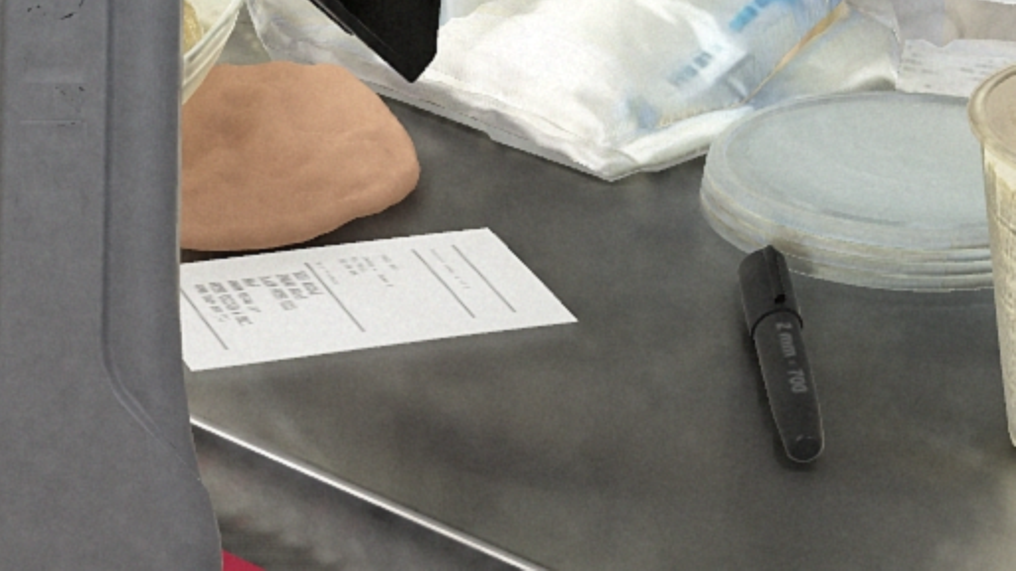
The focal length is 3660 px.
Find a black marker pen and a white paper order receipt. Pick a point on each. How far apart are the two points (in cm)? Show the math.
Black marker pen: pixel (775, 368), depth ≈ 112.3 cm
White paper order receipt: pixel (467, 263), depth ≈ 121.7 cm
Difference across the image ≈ 9.7 cm
Depth difference = 121.7 − 112.3 = 9.4 cm
Total distance = √(difference across the image² + depth difference²) = √(9.7² + 9.4²) = 13.5 cm
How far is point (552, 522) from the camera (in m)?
1.05
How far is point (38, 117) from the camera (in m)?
0.70
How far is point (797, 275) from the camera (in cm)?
122.2
